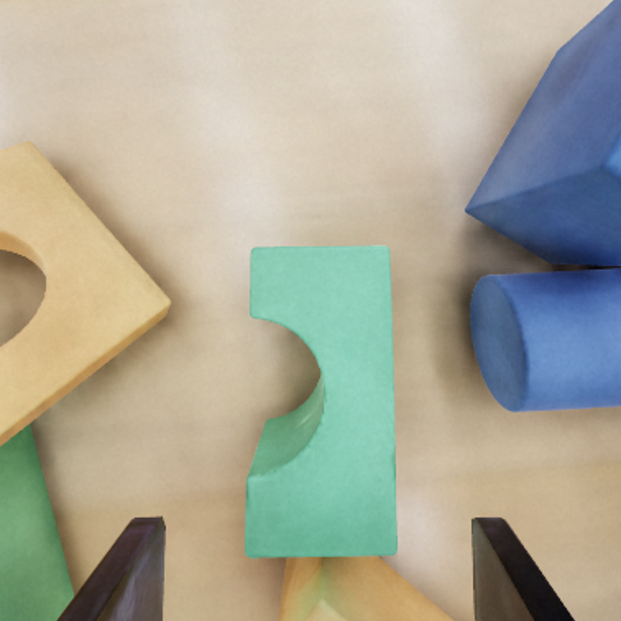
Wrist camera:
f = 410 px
distance from pixel (547, 148) to the small blue block @ (595, 342) is roughly 5.1 cm
The depth gap between the small green arch block @ (303, 511) and the farther pixel (409, 561) is 4.3 cm.
Between pixel (459, 505) and pixel (547, 148), the lens is nearest to pixel (547, 148).
The camera is separated from the small blue block @ (595, 342) by 10.9 cm.
The camera's distance to pixel (296, 10) comes out to 13.3 cm.
